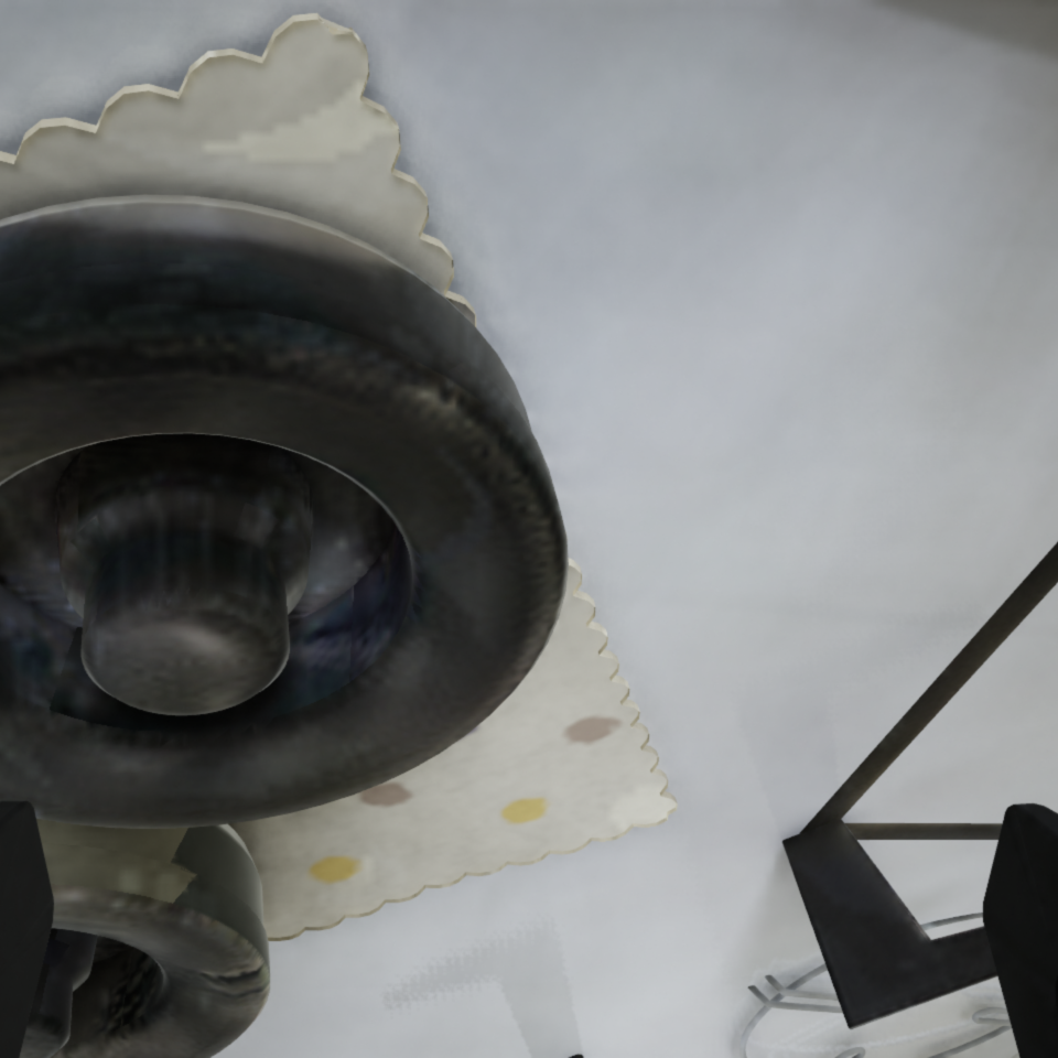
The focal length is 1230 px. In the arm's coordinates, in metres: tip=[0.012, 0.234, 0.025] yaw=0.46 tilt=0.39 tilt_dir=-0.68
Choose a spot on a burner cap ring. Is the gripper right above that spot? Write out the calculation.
Burner cap ring: pixel (105, 628)
Spot straight below the gripper: (392, 213)
Error right in the image ≈ -0.050 m
Error up in the image ≈ -0.041 m
Image right, in the arm's axes = (cos(yaw), sin(yaw)) = (cos(0.46), sin(0.46)) = (0.896, 0.444)
Image up, in the arm's axes = (-sin(yaw), cos(yaw)) = (-0.444, 0.896)
Move = error right · image right + error up · image up = -0.050 · (0.896, 0.444) + (-0.041) · (-0.444, 0.896) = (-0.027, -0.059) m
New position = tip + move = (0.012, 0.234) + (-0.027, -0.059) = (-0.015, 0.175) m
Distance to move = √((-0.027)² + (-0.059)²) = 0.065 m
Lined up (within 0.02 m)? 0.065 ≥ 0.02, so no
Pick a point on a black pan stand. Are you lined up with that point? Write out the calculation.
Black pan stand: pixel (908, 970)
Spot straight below the gripper: (392, 213)
Error right in the image ≈ 0.127 m
Error up in the image ≈ -0.229 m
Image right, in the arm's axes = (cos(yaw), sin(yaw)) = (cos(0.46), sin(0.46)) = (0.896, 0.444)
Image up, in the arm's axes = (-sin(yaw), cos(yaw)) = (-0.444, 0.896)
Move = error right · image right + error up · image up = 0.127 · (0.896, 0.444) + (-0.229) · (-0.444, 0.896) = (0.215, -0.149) m
New position = tip + move = (0.012, 0.234) + (0.215, -0.149) = (0.227, 0.085) m
Distance to move = √(0.215² + (-0.149)²) = 0.262 m
Lined up (within 0.02 m)? 0.262 ≥ 0.02, so no
